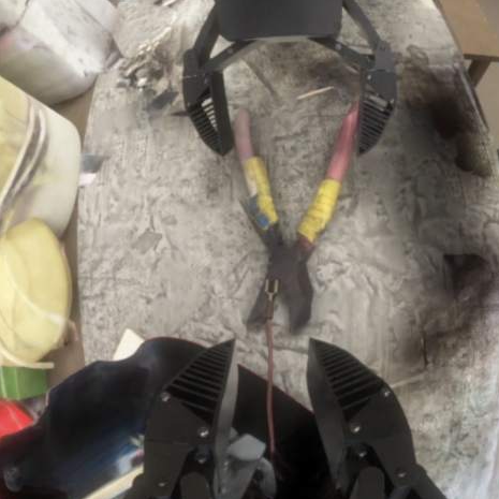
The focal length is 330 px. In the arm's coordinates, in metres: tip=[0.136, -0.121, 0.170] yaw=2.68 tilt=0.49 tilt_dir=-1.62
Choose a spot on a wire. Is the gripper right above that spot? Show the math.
Wire: pixel (270, 293)
Going straight down, the gripper lands at: (294, 332)
Offset right in the image ~ -0.007 m
Offset up in the image ~ 0.032 m
Image right, in the arm's axes = (cos(yaw), sin(yaw)) = (cos(2.68), sin(2.68)) = (-0.895, 0.445)
Image up, in the arm's axes = (-sin(yaw), cos(yaw)) = (-0.445, -0.895)
Move = offset right * image right + offset up * image up = -0.007 * (-0.895, 0.445) + 0.032 * (-0.445, -0.895) = (-0.008, -0.032) m
New position = tip + move = (0.136, -0.121) + (-0.008, -0.032) = (0.128, -0.153) m
Distance to move = sqrt((-0.008)**2 + (-0.032)**2) = 0.033 m
Lined up (within 0.02 m)? 0.033 >= 0.02, so no
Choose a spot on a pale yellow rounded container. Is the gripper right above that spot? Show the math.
Pale yellow rounded container: pixel (8, 234)
Going straight down, the gripper lands at: (294, 332)
Offset right in the image ~ -0.258 m
Offset up in the image ~ 0.077 m
Image right, in the arm's axes = (cos(yaw), sin(yaw)) = (cos(2.68), sin(2.68)) = (-0.895, 0.445)
Image up, in the arm's axes = (-sin(yaw), cos(yaw)) = (-0.445, -0.895)
Move = offset right * image right + offset up * image up = -0.258 * (-0.895, 0.445) + 0.077 * (-0.445, -0.895) = (0.197, -0.184) m
New position = tip + move = (0.136, -0.121) + (0.197, -0.184) = (0.333, -0.305) m
Distance to move = sqrt(0.197**2 + (-0.184)**2) = 0.270 m
Lined up (within 0.02 m)? 0.270 >= 0.02, so no
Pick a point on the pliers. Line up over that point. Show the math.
Pliers: pixel (301, 288)
Going straight down, the gripper lands at: (294, 332)
Offset right in the image ~ 0.006 m
Offset up in the image ~ 0.037 m
Image right, in the arm's axes = (cos(yaw), sin(yaw)) = (cos(2.68), sin(2.68)) = (-0.895, 0.445)
Image up, in the arm's axes = (-sin(yaw), cos(yaw)) = (-0.445, -0.895)
Move = offset right * image right + offset up * image up = 0.006 * (-0.895, 0.445) + 0.037 * (-0.445, -0.895) = (-0.022, -0.030) m
New position = tip + move = (0.136, -0.121) + (-0.022, -0.030) = (0.114, -0.151) m
Distance to move = sqrt((-0.022)**2 + (-0.030)**2) = 0.037 m
Already lined up (within 0.02 m)? 0.037 >= 0.02, so no
